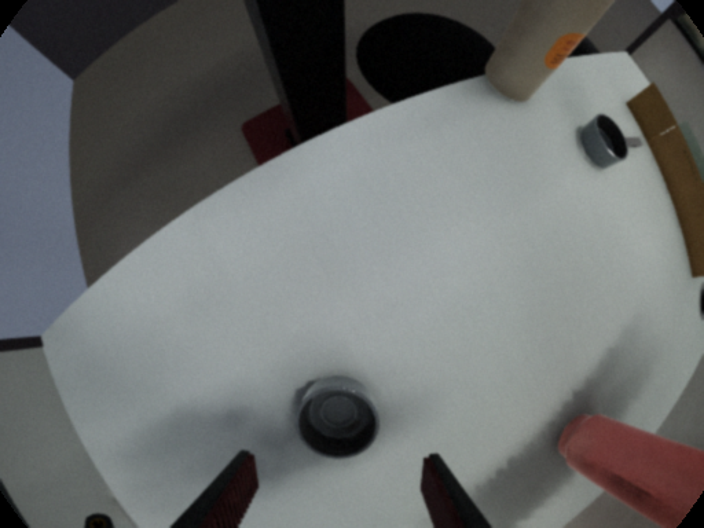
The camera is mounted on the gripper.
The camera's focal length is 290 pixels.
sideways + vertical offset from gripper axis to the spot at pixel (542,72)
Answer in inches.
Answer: right: 6.6, then up: 10.6
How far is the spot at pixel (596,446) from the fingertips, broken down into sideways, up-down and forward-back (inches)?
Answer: right: 7.9, then down: 1.6, then forward: 0.8
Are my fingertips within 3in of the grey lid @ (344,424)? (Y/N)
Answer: Y
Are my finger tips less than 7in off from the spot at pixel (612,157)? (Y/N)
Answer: N
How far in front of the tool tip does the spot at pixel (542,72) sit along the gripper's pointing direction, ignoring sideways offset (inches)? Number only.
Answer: 0.7
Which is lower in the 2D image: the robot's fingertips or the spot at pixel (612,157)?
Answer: the robot's fingertips
